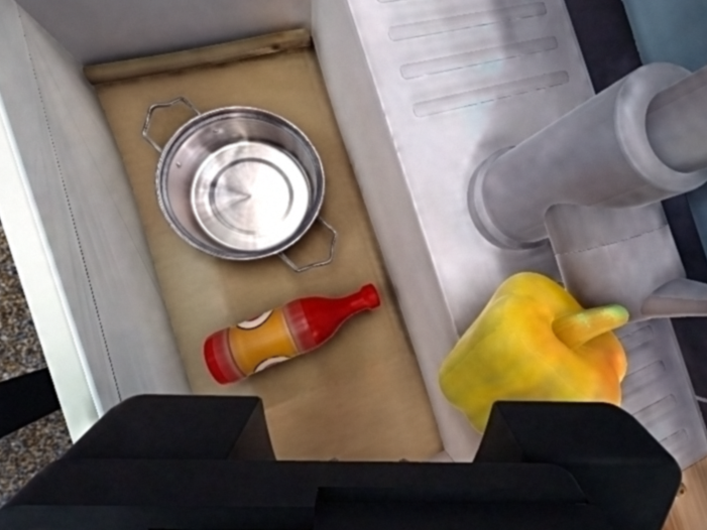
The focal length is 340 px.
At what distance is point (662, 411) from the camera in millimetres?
157

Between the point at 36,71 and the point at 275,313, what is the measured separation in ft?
0.55

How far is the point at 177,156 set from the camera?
217 millimetres

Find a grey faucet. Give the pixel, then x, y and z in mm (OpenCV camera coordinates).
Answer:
[609,270], at (82, 1, 100)

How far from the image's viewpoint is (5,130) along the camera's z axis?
0.475 ft

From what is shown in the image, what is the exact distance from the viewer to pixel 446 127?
6.02 inches

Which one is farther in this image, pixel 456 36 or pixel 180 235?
pixel 180 235

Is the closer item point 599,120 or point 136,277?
point 599,120

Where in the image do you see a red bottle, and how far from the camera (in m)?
(291,323), 0.202 m

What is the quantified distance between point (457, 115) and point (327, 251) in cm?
12.5

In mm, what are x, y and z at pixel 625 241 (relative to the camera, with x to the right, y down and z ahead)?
(85, -8, 96)

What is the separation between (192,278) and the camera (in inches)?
9.10

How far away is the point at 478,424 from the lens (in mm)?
120

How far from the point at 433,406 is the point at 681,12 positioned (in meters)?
0.24

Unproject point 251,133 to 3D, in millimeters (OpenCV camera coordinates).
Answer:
(-68, -92, 238)

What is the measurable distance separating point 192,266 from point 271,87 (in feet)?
0.45

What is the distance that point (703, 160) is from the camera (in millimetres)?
74

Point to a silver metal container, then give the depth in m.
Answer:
(231, 156), 0.241 m

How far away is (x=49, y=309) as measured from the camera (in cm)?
14.3

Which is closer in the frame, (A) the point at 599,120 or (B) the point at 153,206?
(A) the point at 599,120
